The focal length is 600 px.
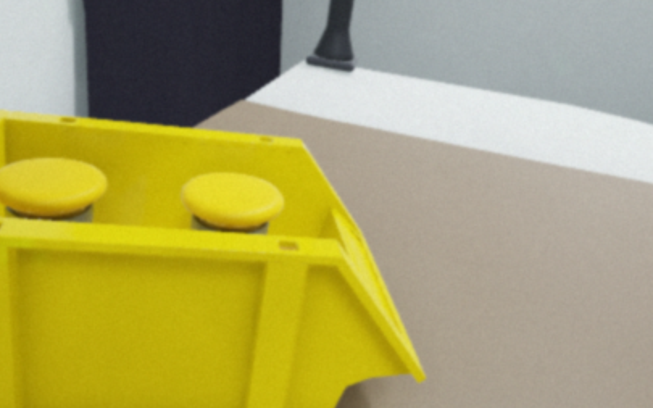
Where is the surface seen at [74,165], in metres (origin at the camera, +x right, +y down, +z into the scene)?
(-0.097, -0.015, 0.228)

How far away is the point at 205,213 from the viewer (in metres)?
0.216

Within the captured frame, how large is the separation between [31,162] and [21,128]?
0.036 metres

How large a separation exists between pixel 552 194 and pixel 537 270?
0.150 meters

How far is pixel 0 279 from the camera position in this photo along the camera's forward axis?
0.175 metres

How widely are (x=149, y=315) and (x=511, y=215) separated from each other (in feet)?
1.048

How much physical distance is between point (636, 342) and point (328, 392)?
183mm

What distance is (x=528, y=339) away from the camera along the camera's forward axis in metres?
0.304

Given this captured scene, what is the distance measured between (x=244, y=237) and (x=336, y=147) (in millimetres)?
348

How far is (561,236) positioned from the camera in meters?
0.427

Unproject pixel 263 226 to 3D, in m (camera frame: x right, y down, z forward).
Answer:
(-0.025, 0.008, 0.233)

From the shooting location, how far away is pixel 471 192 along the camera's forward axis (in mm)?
479

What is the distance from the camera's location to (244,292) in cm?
20.0

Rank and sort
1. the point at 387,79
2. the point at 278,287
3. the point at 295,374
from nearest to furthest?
1. the point at 278,287
2. the point at 295,374
3. the point at 387,79

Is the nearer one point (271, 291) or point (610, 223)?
point (271, 291)

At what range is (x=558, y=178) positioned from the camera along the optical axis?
546mm

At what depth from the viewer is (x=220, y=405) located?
21.9 cm

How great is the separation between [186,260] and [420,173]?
0.337 m

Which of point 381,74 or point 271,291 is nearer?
point 271,291

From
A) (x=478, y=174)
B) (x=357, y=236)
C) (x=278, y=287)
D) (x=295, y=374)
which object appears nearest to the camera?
(x=278, y=287)

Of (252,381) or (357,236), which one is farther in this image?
(357,236)

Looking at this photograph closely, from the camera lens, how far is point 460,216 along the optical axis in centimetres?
43.1

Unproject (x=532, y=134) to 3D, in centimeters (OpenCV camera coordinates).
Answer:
(23.3, -8.0, 68.2)
